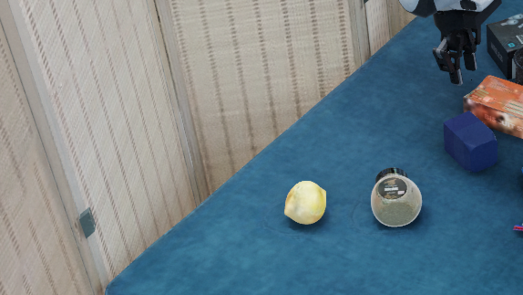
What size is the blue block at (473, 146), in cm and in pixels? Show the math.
Real span ≈ 11.7 cm
Edges: (448, 120), (492, 165)
Span in pixels = sqrt((492 - 448)^2 + (165 - 120)^2) = 63 px
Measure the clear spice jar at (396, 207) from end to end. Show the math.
Real span ≈ 9.2 cm
Edges: (396, 174), (396, 226)
Span in pixels = 226 - 174 = 52 px
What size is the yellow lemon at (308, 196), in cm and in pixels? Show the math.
Real span ≈ 7.7 cm
Edges: (296, 221), (315, 183)
Span in pixels = sqrt((315 - 296)^2 + (221 - 183)^2) = 42 px
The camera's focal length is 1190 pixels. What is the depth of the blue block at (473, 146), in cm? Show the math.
Distance from the camera = focal length * real span / span in pixels = 1190 * 11.7 / 63 = 221.0 cm
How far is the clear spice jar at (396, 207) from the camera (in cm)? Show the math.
Distance from the camera = focal length * real span / span in pixels = 1190 * 9.2 / 52 = 210.5 cm
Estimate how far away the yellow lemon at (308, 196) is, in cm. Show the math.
Distance from the camera = focal length * real span / span in pixels = 1190 * 7.7 / 42 = 218.2 cm
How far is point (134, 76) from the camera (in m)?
2.30
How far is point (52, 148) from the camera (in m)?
2.01
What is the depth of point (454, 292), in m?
2.00
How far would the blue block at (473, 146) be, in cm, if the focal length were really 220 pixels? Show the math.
Distance from the camera = focal length * real span / span in pixels = 220 * 11.7 / 63 = 40.9 cm
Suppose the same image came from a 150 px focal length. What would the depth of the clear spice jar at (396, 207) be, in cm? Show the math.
Distance from the camera = focal length * real span / span in pixels = 150 * 9.2 / 52 = 26.5 cm
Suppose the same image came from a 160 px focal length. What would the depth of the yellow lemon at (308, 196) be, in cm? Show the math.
Distance from the camera = focal length * real span / span in pixels = 160 * 7.7 / 42 = 29.3 cm
